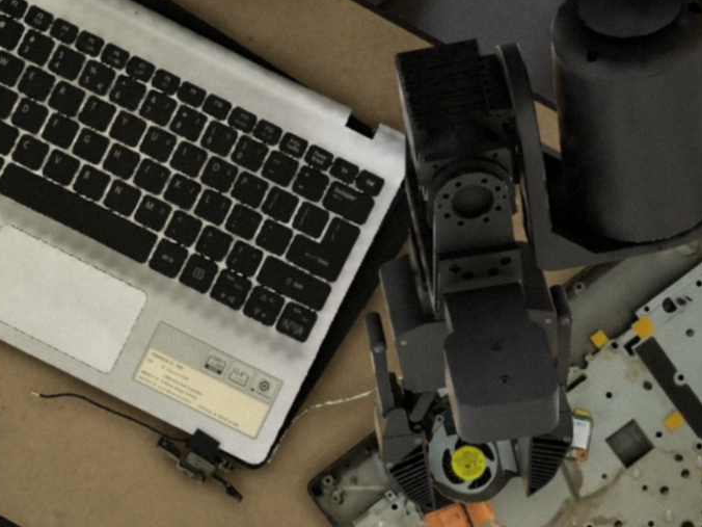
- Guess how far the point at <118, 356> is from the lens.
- Around 146 centimetres.
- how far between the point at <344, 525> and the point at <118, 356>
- Around 16 centimetres.
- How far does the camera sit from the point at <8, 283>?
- Looks like 146 centimetres.
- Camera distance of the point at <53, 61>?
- The point at <53, 61> sits about 147 centimetres away.
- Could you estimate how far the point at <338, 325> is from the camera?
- Looks like 147 centimetres.
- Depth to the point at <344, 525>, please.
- The point at <344, 525> sits about 147 centimetres away.
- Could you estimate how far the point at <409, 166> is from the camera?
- I'd estimate 133 centimetres.
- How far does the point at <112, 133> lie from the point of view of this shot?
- The camera is 147 centimetres from the point at <112, 133>.
